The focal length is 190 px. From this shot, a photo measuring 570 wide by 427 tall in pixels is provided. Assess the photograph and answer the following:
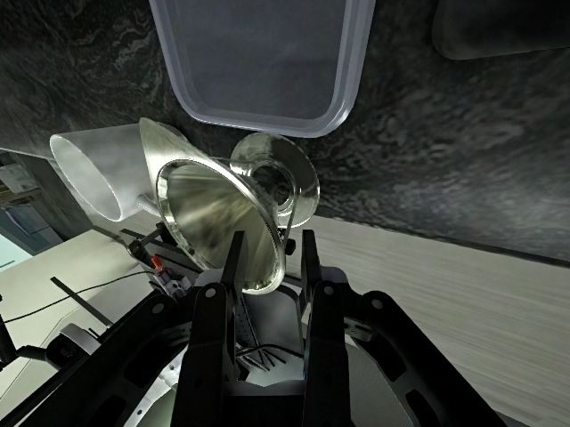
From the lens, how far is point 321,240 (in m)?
1.359

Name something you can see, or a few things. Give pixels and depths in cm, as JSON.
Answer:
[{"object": "cone-shaped coffee filter", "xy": [192, 181], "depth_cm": 13.9}]

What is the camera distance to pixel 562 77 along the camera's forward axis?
86 mm

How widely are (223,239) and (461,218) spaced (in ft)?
0.590

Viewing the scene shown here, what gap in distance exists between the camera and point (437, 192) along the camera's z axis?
13.0 centimetres

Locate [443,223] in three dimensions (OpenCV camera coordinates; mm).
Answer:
(114, 7, 138)

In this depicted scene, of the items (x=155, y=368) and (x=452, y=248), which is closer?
(x=155, y=368)

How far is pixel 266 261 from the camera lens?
142 mm

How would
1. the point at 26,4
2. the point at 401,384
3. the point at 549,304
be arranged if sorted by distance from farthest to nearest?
1. the point at 549,304
2. the point at 26,4
3. the point at 401,384

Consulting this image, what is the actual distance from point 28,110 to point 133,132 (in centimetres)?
40.3

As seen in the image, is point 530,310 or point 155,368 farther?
point 530,310

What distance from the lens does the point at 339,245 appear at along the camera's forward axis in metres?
1.305

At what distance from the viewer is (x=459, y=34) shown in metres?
0.061

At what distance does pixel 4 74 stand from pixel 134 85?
0.352 metres

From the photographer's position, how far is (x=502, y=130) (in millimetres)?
102

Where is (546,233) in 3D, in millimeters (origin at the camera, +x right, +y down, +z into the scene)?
(157, 12, 116)

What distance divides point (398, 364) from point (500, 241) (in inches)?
4.61

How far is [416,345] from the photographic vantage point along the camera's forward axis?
6.4cm
